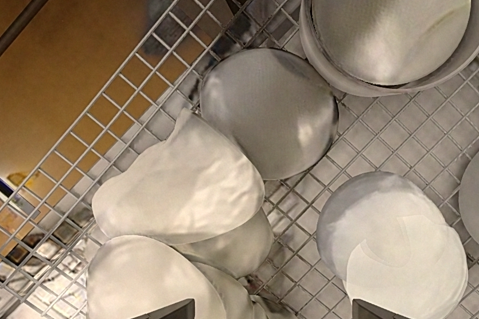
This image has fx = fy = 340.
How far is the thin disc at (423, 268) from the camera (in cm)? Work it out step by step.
True size ≈ 12.8 cm
Endpoints: (352, 251), (467, 280)
Size in pixels = √((467 − 352)² + (280 − 251)²) = 119 px
Distance = focal length × true size / size in pixels = 340 × 12.8 / 119 = 36.6 cm
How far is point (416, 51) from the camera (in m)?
0.26
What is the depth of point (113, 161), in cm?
32.9
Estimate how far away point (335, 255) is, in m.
0.34
